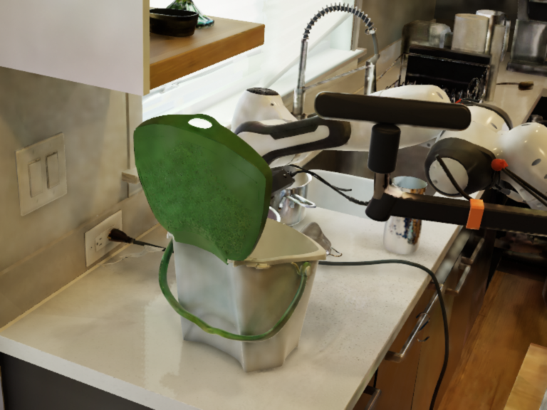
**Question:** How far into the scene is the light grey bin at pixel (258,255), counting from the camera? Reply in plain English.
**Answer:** The camera is separated from the light grey bin at pixel (258,255) by 4.7 ft.

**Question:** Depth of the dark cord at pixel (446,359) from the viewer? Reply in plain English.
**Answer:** From the lens, the dark cord at pixel (446,359) is about 5.7 ft away.

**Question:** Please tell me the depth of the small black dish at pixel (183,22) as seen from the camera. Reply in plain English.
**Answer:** The z-distance from the camera to the small black dish at pixel (183,22) is 4.1 ft.

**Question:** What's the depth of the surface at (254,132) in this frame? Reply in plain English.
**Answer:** The range from the camera to the surface at (254,132) is 4.8 ft.

